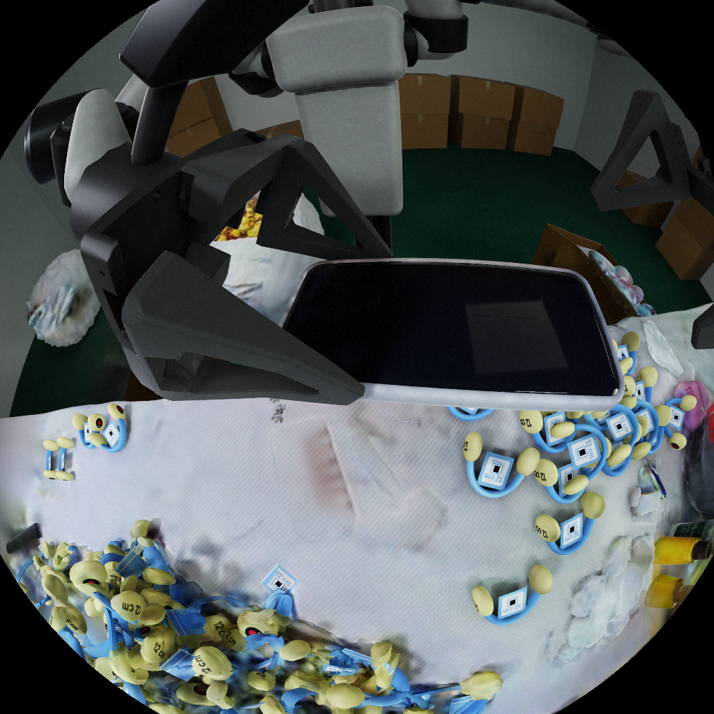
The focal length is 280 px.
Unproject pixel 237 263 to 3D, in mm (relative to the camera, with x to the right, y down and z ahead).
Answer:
(-519, -404, 1099)

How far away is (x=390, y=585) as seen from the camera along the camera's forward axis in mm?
286

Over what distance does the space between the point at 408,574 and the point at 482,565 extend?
102 millimetres

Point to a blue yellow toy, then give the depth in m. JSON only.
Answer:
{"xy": [526, 466], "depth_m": 0.300}

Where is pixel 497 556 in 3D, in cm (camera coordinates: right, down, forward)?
(19.2, 27.2, 28.3)

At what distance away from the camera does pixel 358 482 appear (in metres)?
0.36

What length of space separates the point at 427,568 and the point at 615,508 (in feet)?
1.07

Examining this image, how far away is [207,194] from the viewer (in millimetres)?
75

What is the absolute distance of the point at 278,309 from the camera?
1.15 m

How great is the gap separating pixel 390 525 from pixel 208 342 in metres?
0.36

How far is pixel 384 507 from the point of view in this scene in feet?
1.12

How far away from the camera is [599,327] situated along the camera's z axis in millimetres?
94

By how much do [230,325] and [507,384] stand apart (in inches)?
3.60

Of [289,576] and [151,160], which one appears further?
[289,576]

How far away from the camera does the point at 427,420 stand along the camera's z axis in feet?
1.29

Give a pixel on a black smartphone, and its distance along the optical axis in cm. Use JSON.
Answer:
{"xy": [465, 306], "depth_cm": 11.5}

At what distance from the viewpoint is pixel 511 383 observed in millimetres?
91

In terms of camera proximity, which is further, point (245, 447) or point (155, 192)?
point (245, 447)

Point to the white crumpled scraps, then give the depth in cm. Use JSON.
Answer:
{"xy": [613, 545], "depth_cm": 23.1}

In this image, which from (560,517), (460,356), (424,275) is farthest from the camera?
(560,517)
